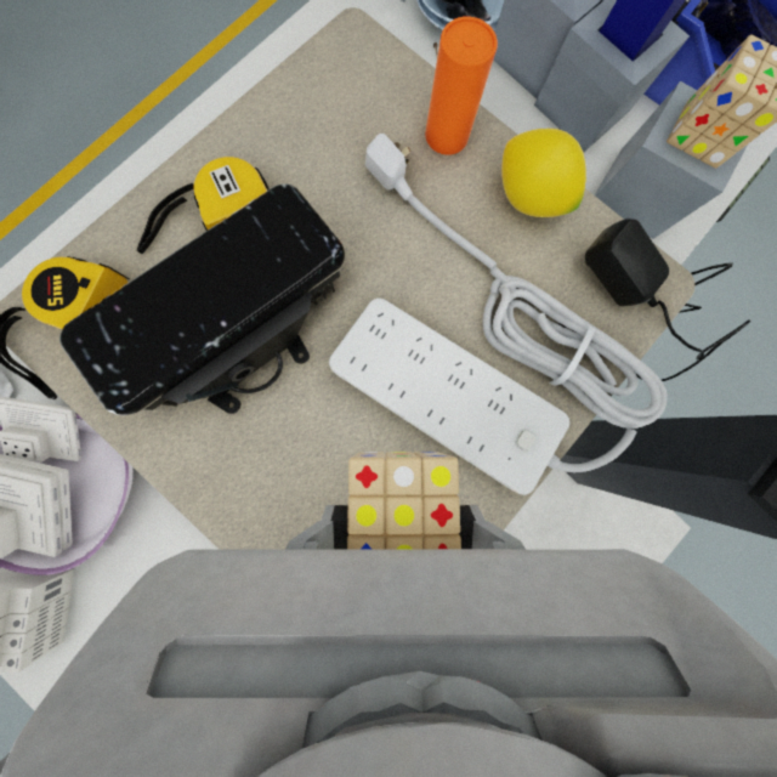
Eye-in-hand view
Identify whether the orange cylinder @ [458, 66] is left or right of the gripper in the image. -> I'd say right.
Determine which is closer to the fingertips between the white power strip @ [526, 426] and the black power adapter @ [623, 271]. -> Looks like the white power strip.
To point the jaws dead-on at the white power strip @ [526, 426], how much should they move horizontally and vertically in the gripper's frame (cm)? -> To center the white power strip @ [526, 426] on the tool axis, the gripper moves 11.6 centimetres to the right and 1.7 centimetres up.
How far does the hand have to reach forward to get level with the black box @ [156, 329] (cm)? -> It's 9.3 centimetres.
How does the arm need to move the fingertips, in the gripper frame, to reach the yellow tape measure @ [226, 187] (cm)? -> 16.1 centimetres to the left, 23.3 centimetres up and 16.7 centimetres forward from the fingertips.
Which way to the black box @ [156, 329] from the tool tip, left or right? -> The black box @ [156, 329]? left.
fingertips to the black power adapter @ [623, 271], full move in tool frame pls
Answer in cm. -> The hand-frame displacement from the fingertips to the black power adapter @ [623, 271] is 21.3 centimetres to the right, 15.6 centimetres up and 14.9 centimetres forward.
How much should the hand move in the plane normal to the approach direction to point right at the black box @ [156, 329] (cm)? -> The in-plane displacement from the gripper axis to the black box @ [156, 329] amounts to 19.3 centimetres to the left and 10.3 centimetres up.
